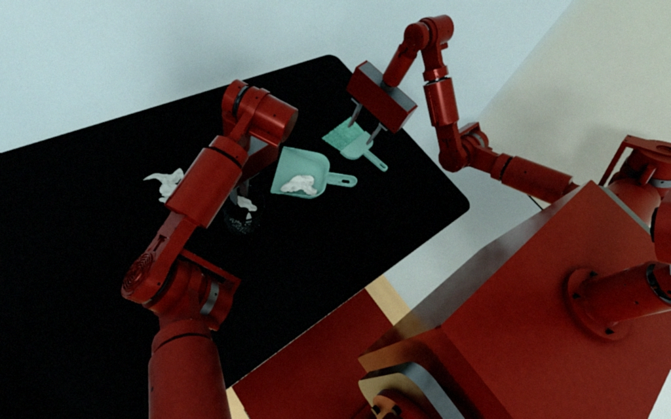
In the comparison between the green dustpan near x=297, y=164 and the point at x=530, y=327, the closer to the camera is the point at x=530, y=327.
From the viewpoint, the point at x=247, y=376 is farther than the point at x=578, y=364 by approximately 798 mm.
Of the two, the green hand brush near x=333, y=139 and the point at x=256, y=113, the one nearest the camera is the point at x=256, y=113.
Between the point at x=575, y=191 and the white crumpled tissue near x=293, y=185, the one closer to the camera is the point at x=575, y=191.
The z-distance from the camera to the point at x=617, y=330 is 326 mm.
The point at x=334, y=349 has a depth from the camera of 1211 mm.
